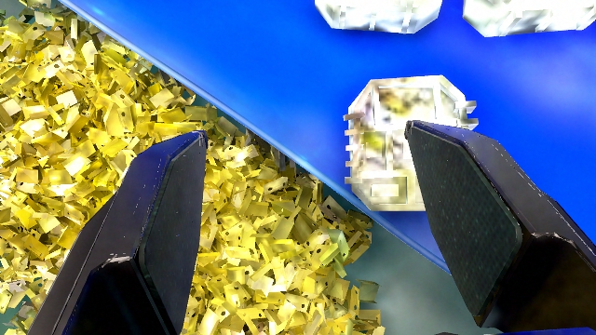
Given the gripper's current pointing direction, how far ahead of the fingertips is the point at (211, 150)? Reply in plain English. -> In the pointing direction, the distance still to close between the jaws and the point at (211, 150) is 59 mm.
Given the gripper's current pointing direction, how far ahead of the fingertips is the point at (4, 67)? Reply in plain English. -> In the pointing direction, the distance still to close between the jaws and the point at (4, 67) is 123 mm.
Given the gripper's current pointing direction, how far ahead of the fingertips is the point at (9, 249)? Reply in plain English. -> In the pointing direction, the distance still to close between the jaws and the point at (9, 249) is 51 mm.
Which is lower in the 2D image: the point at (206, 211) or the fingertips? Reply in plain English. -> The point at (206, 211) is lower in the 2D image.
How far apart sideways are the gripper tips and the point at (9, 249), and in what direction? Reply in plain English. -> The left/right displacement of the point at (9, 249) relative to the tool tip is 158 mm left.
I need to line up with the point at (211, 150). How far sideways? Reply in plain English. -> With respect to the gripper tips, the lateral displacement of the point at (211, 150) is 41 mm left.
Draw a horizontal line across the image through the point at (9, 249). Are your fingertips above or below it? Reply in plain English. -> The fingertips appear above the point at (9, 249) in the image.
